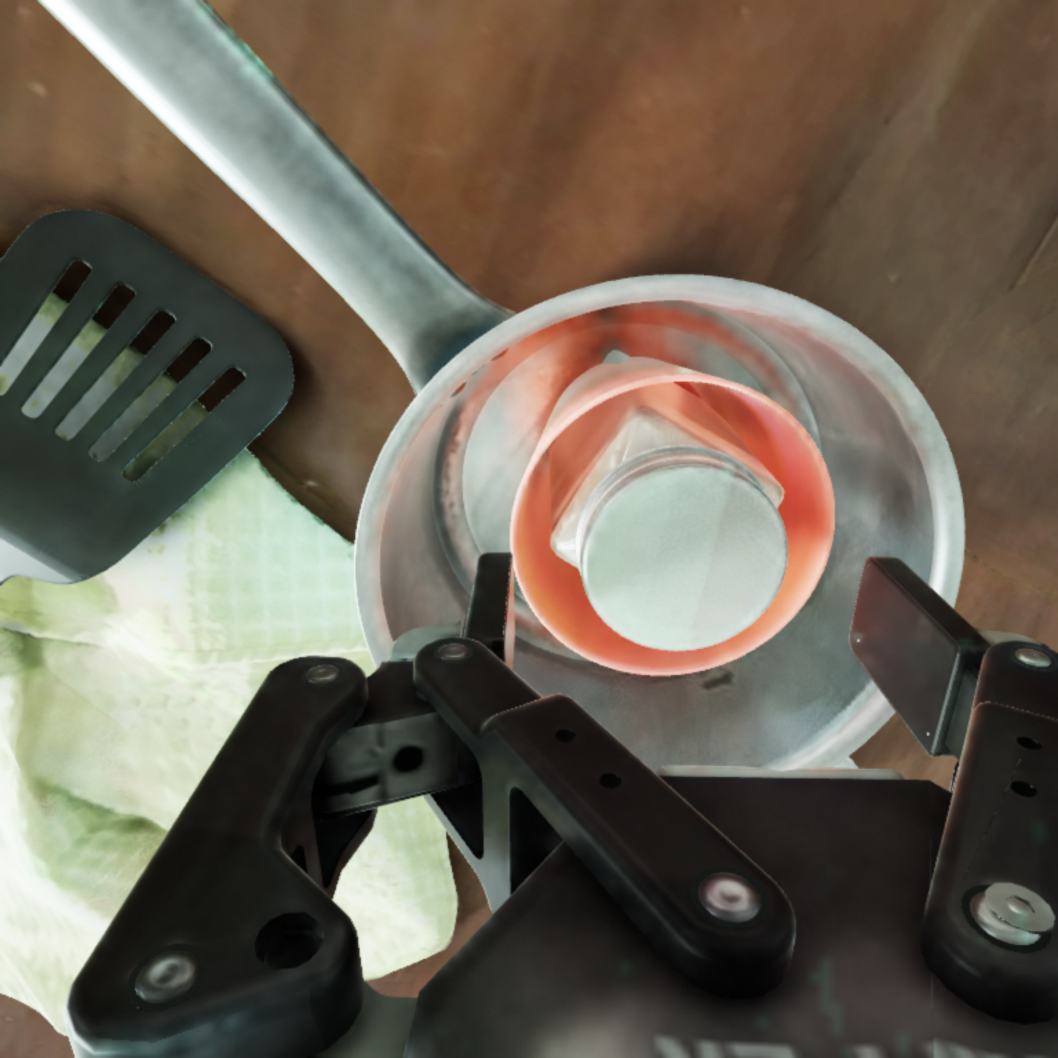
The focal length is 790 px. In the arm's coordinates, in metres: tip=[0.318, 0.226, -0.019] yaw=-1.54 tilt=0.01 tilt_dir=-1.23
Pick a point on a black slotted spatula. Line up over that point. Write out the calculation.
Black slotted spatula: pixel (43, 478)
Where the gripper would land: (671, 561)
Error right in the picture ≈ -0.171 m
Error up in the picture ≈ 0.000 m
Picture right, in the arm's axes = (cos(yaw), sin(yaw)) = (cos(-1.54), sin(-1.54)) = (0.031, -1.000)
Picture up, in the arm's axes = (-sin(yaw), cos(yaw)) = (1.000, 0.031)
Move = error right × picture right + error up × picture up = -0.171 × (0.031, -1.000) + 0.000 × (1.000, 0.031) = (-0.005, 0.171) m
Goal = tip + move = (0.318, 0.226) + (-0.005, 0.171) = (0.313, 0.397) m
Distance to move = √((-0.005)² + 0.171²) = 0.171 m
Already lined up (within 0.02 m)? 0.171 ≥ 0.02, so no
